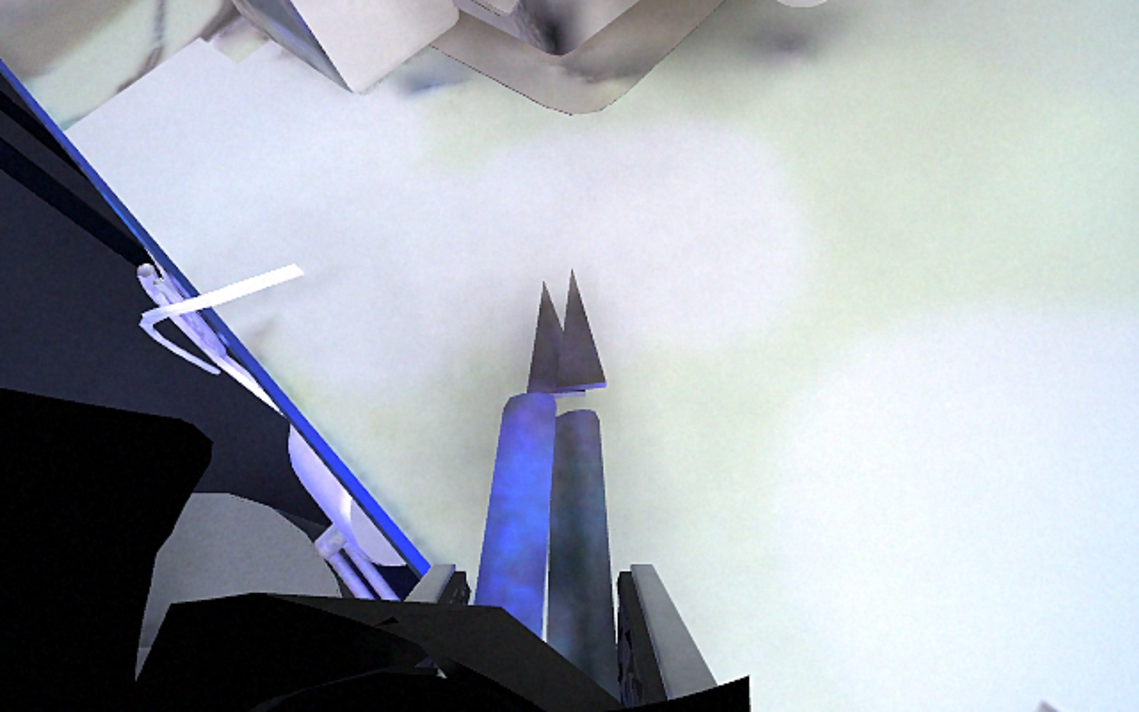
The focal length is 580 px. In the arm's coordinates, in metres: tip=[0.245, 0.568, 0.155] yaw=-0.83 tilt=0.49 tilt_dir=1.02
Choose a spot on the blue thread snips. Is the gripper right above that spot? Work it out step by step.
Blue thread snips: at (570, 517)
Where the gripper would land: (583, 638)
Offset right in the image ≈ 0.005 m, ignoring height (the point only appears left of the landing spot because of the viewpoint)
Offset up in the image ≈ 0.020 m
Image right, in the arm's axes = (cos(yaw), sin(yaw)) = (cos(-0.83), sin(-0.83)) = (0.675, -0.738)
Image up, in the arm's axes = (-sin(yaw), cos(yaw)) = (0.738, 0.675)
Move = offset right × image right + offset up × image up = 0.005 × (0.675, -0.738) + 0.020 × (0.738, 0.675) = (0.018, 0.010) m
Goal = tip + move = (0.245, 0.568) + (0.018, 0.010) = (0.263, 0.578) m
Length of the move = √(0.018² + 0.010²) = 0.021 m
Lined up (within 0.02 m)? 0.021 ≥ 0.02, so no
